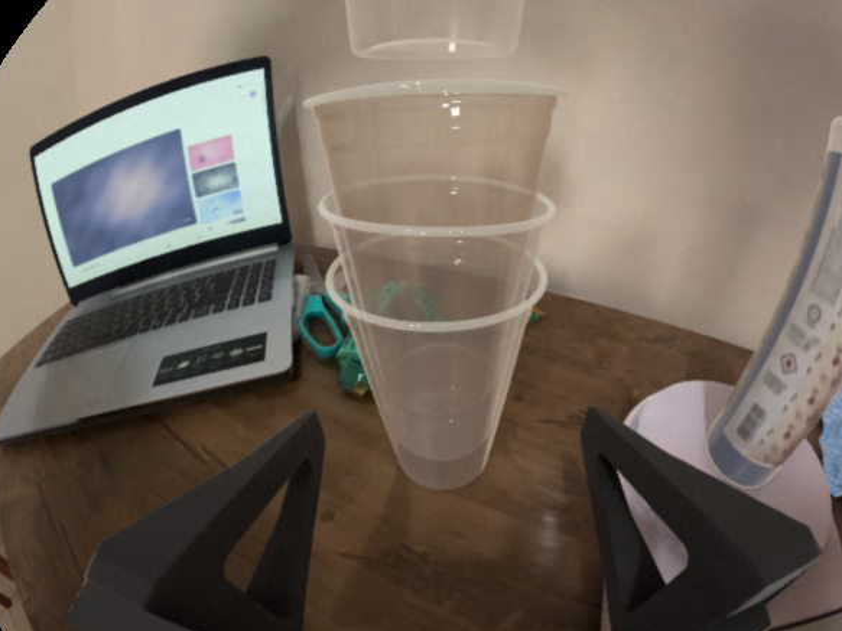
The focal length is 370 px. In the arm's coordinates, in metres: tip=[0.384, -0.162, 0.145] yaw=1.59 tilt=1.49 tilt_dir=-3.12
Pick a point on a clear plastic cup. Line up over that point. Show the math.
Clear plastic cup: pixel (429, 370)
Where the gripper would land: (450, 533)
Offset right in the image ≈ -0.007 m
Offset up in the image ≈ 0.015 m
Image right, in the arm's axes = (cos(yaw), sin(yaw)) = (cos(1.59), sin(1.59)) = (-0.019, 1.000)
Image up, in the arm's axes = (-sin(yaw), cos(yaw)) = (-1.000, -0.019)
Move = offset right × image right + offset up × image up = -0.007 × (-0.019, 1.000) + 0.015 × (-1.000, -0.019) = (-0.015, -0.007) m
Target = tip + move = (0.384, -0.162) + (-0.015, -0.007) = (0.369, -0.169) m
Distance to move = √((-0.015)² + (-0.007)²) = 0.017 m
Lined up to begin with (within 0.02 m)? 0.017 < 0.02, so yes
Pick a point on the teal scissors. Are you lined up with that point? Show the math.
Teal scissors: pixel (308, 314)
Where the gripper would land: (450, 533)
Offset right in the image ≈ -0.119 m
Offset up in the image ≈ 0.178 m
Image right, in the arm's axes = (cos(yaw), sin(yaw)) = (cos(1.59), sin(1.59)) = (-0.019, 1.000)
Image up, in the arm's axes = (-sin(yaw), cos(yaw)) = (-1.000, -0.019)
Move = offset right × image right + offset up × image up = -0.119 × (-0.019, 1.000) + 0.178 × (-1.000, -0.019) = (-0.176, -0.122) m
Target = tip + move = (0.384, -0.162) + (-0.176, -0.122) = (0.208, -0.284) m
Distance to move = √((-0.176)² + (-0.122)²) = 0.214 m
Lined up (within 0.02 m)? 0.214 ≥ 0.02, so no
